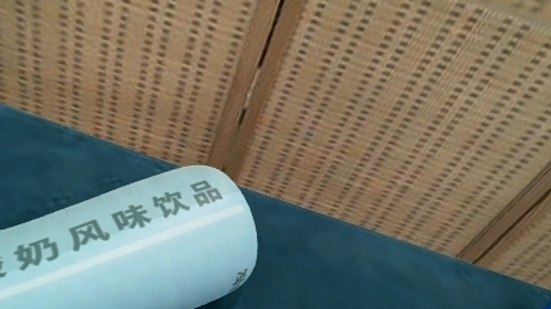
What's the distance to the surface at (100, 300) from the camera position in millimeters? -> Roughly 110 mm.
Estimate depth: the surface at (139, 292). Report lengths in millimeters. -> Roughly 118 mm.
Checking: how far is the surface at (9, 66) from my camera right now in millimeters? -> Roughly 577 mm.
